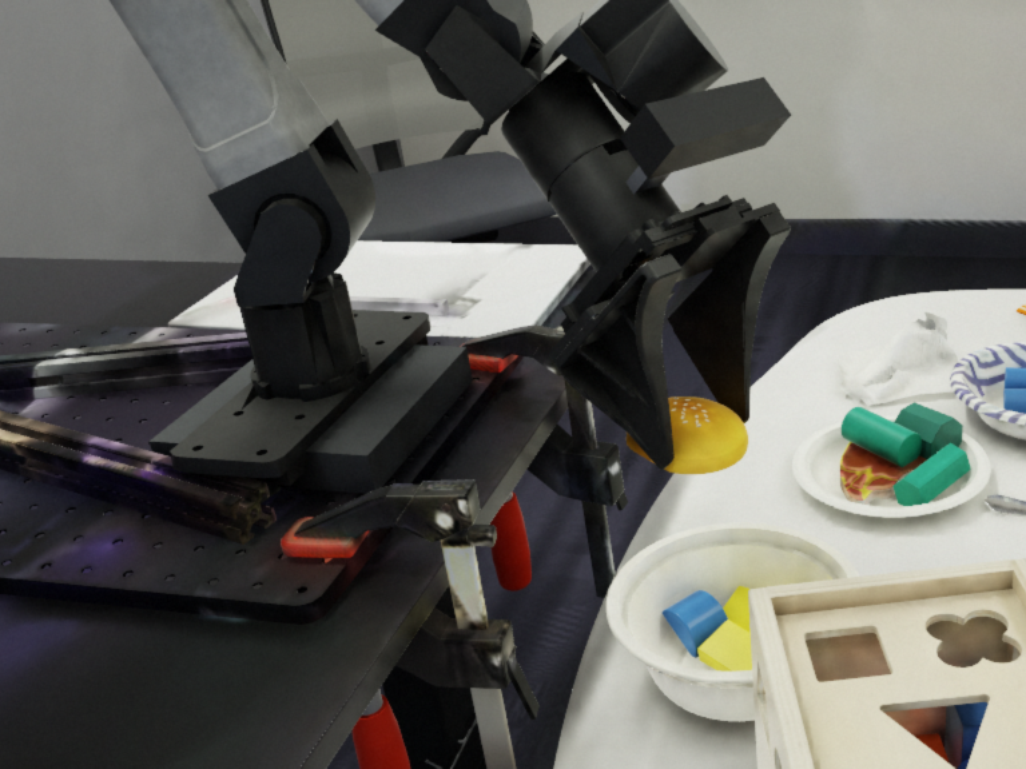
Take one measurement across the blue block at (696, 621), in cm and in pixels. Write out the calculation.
True size ≈ 3.4 cm
Opposite edges: (677, 635), (721, 605)
Apparent size = √((721 - 677)² + (635 - 605)²) = 53 px
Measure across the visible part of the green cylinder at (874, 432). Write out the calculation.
True size ≈ 6.6 cm
Opposite edges: (844, 418), (919, 454)
Apparent size = √((919 - 844)² + (454 - 418)²) = 83 px
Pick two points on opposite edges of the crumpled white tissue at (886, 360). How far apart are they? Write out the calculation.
True size ≈ 10.6 cm
Opposite edges: (840, 368), (953, 349)
Apparent size = √((953 - 840)² + (368 - 349)²) = 115 px
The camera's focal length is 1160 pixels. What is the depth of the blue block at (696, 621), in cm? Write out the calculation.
Depth = focal length · true size / apparent size = 1160 · 3.4 / 53 = 74.4 cm
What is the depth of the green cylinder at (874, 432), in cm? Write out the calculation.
Depth = focal length · true size / apparent size = 1160 · 6.6 / 83 = 92.2 cm
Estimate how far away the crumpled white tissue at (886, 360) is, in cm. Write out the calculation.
Depth = focal length · true size / apparent size = 1160 · 10.6 / 115 = 106.9 cm
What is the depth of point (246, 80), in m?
0.606
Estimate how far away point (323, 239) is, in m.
0.637
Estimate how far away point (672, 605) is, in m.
0.750
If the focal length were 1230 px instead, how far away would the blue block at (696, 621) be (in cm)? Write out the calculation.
Depth = focal length · true size / apparent size = 1230 · 3.4 / 53 = 78.9 cm
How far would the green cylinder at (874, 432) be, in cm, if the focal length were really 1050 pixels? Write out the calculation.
Depth = focal length · true size / apparent size = 1050 · 6.6 / 83 = 83.5 cm
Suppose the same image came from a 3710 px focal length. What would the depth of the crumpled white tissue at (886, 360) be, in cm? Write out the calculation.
Depth = focal length · true size / apparent size = 3710 · 10.6 / 115 = 342.0 cm
